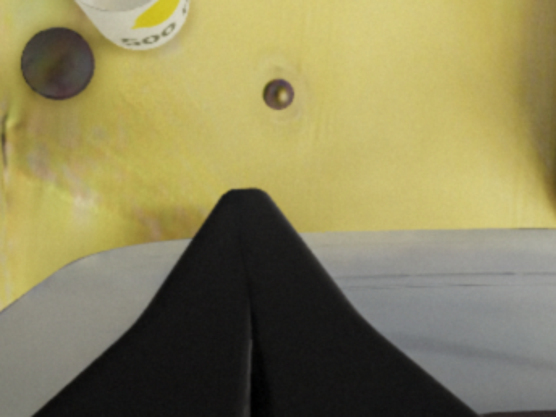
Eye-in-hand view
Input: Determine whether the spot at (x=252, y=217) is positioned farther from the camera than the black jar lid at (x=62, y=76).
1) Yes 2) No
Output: 2)
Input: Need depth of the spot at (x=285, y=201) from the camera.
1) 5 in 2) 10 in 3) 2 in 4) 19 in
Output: 4)
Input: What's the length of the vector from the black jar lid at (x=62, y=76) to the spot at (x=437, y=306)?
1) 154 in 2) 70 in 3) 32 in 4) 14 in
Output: 4)
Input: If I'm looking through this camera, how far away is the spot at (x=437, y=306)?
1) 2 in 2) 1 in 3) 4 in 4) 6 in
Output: 4)
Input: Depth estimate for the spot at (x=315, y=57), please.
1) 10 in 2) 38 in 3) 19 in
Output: 3)
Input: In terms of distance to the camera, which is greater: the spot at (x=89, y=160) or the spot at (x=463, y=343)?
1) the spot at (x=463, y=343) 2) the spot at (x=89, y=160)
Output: 2)
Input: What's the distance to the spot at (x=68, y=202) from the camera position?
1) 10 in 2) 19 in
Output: 2)
